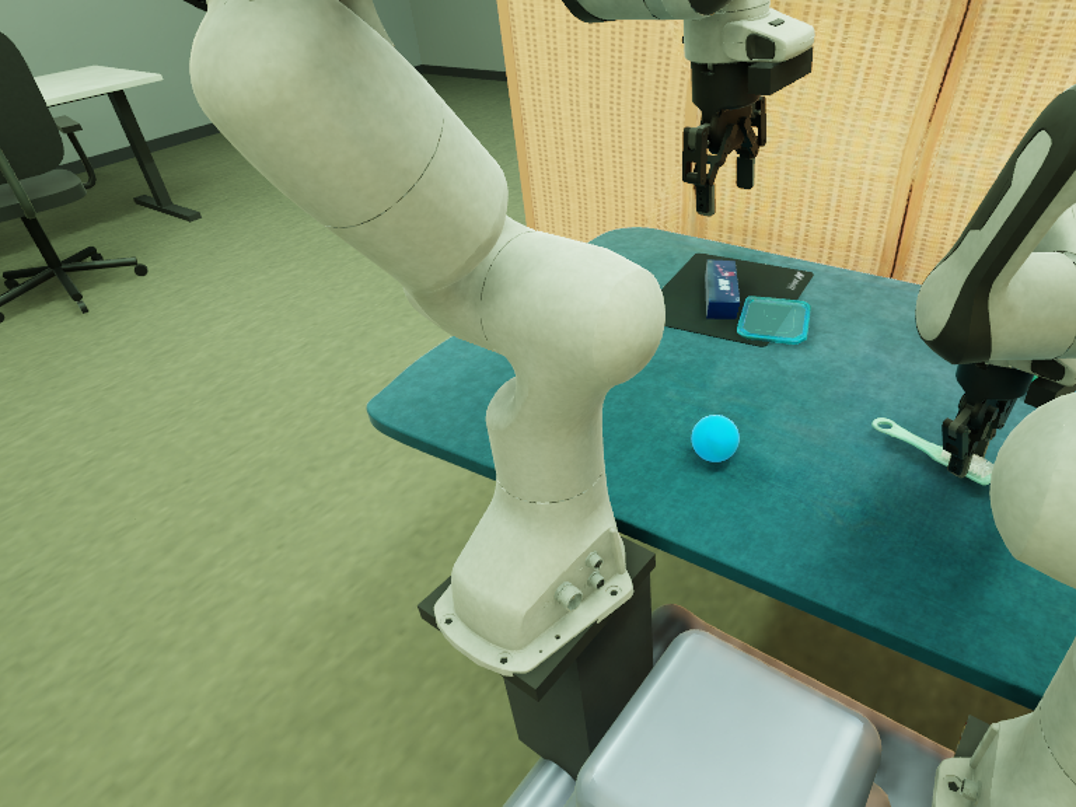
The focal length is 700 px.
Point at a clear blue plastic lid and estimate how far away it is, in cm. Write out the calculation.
Position in the image: (796, 321)
Edges: (741, 316), (808, 323)
Apparent size = sqrt((808 - 741)^2 + (323 - 316)^2) = 67 px
Physical size ≈ 11.2 cm
Depth = focal length * physical size / apparent size = 700 * 11.2 / 67 = 117.0 cm
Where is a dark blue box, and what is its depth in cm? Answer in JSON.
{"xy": [726, 285], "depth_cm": 126.2}
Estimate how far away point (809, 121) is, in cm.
138.3
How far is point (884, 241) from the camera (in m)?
1.413
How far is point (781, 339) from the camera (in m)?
1.153
